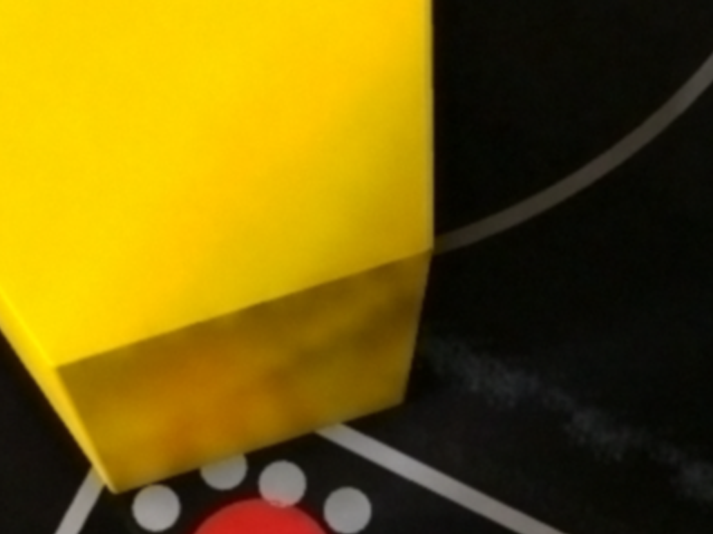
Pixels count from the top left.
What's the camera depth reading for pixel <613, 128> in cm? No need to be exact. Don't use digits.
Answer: seventeen centimetres
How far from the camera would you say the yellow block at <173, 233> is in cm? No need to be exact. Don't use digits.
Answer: twelve centimetres
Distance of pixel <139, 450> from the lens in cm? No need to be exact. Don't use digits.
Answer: fifteen centimetres
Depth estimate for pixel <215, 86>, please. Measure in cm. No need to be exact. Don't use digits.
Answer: thirteen centimetres
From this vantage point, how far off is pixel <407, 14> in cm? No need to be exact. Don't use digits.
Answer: thirteen centimetres
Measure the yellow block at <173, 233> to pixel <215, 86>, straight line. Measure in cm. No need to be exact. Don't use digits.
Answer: one centimetre
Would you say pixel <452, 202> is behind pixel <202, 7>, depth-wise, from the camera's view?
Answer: yep
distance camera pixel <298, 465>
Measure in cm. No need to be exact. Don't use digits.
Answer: sixteen centimetres
